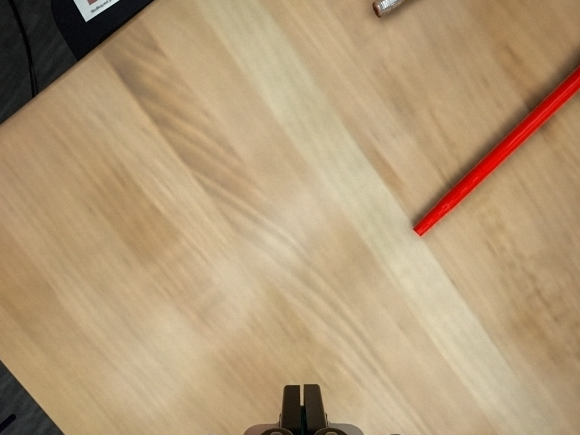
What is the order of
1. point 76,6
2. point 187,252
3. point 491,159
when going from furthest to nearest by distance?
point 76,6
point 187,252
point 491,159

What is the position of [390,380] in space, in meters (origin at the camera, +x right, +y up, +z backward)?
(0.057, -0.092, -0.207)

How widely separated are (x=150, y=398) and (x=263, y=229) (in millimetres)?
119

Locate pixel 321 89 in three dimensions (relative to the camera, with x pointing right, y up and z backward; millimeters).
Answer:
(16, 65, -187)

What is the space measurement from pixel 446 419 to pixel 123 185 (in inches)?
8.74

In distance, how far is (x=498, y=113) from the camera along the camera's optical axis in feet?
0.61

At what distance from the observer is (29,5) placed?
1.14 metres

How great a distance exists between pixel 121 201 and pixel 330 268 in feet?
0.39

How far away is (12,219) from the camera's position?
0.20m

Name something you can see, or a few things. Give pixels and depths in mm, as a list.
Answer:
- red marker (508, 148): 179 mm

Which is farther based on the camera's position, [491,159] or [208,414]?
[208,414]

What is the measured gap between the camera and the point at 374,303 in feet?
0.66

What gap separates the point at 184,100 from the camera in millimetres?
190

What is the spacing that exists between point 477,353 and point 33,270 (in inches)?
9.84

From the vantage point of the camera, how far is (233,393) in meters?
0.21

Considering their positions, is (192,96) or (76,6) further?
(76,6)

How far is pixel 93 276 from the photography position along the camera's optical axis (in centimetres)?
20.5

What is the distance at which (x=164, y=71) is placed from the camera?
18.8 centimetres
